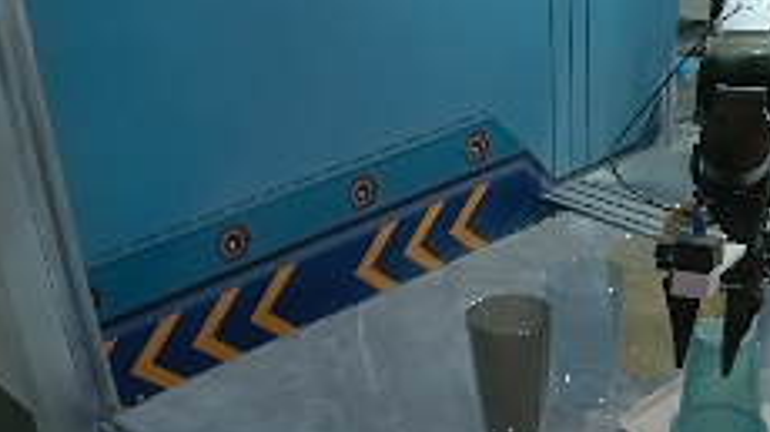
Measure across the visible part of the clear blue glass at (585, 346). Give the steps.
Physical size ≈ 15.2 cm
Edge pixels: (585, 258), (585, 407)
Size in pixels = 407 - 258 = 149 px
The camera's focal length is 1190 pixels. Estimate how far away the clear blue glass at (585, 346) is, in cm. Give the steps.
Depth = focal length · physical size / size in pixels = 1190 · 15.2 / 149 = 121.4 cm
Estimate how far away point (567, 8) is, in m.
1.64
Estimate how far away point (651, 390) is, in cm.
125.2
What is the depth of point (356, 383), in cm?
130.5
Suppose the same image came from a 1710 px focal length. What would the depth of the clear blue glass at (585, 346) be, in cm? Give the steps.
Depth = focal length · physical size / size in pixels = 1710 · 15.2 / 149 = 174.4 cm
